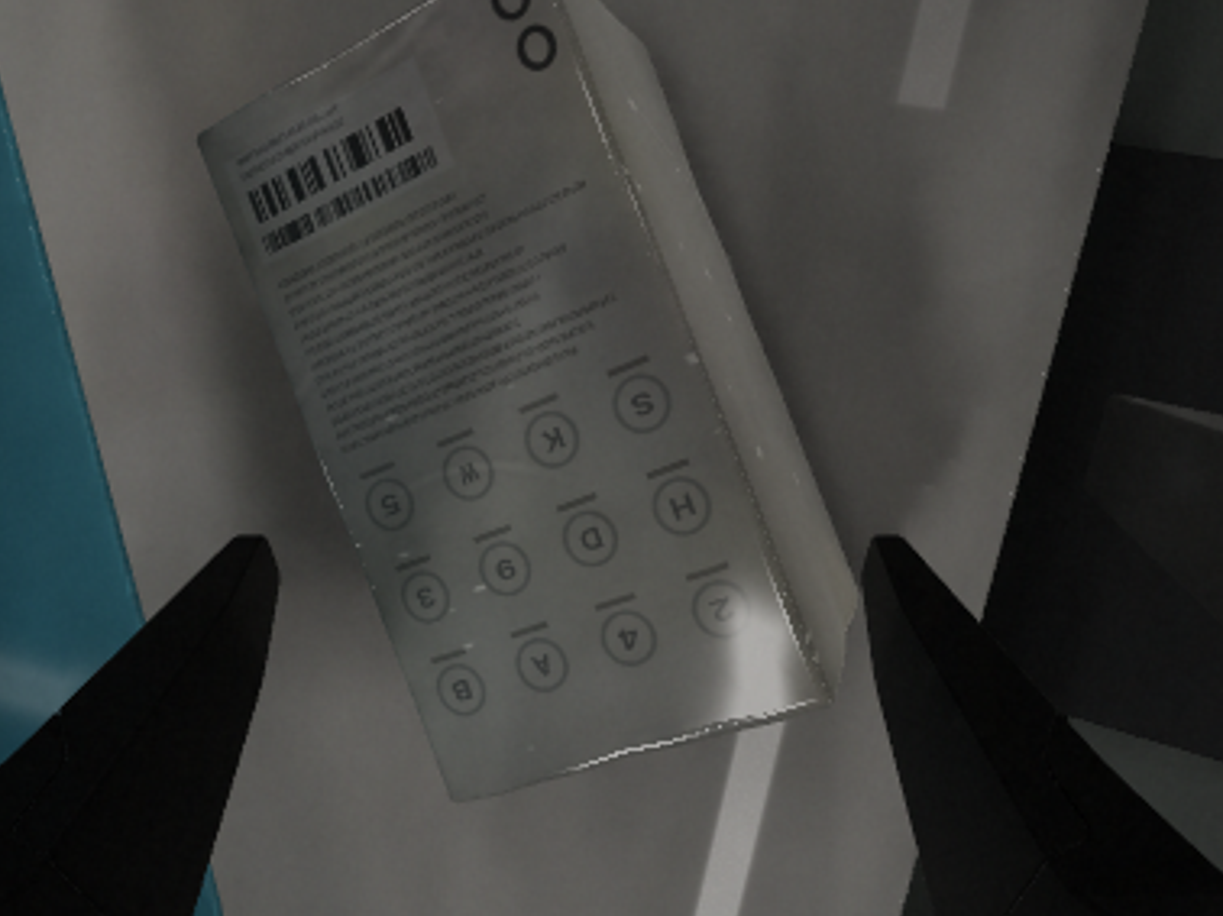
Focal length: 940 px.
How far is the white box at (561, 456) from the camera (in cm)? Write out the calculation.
Real size ≈ 16.6 cm
Edge pixels: (391, 20), (674, 746)
Size in the image = √((674 - 391)² + (746 - 20)²) = 779 px
Depth = focal length × real size / size in the image = 940 × 16.6 / 779 = 20.0 cm
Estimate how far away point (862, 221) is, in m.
0.254
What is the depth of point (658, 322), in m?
0.189
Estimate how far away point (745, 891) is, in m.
0.285
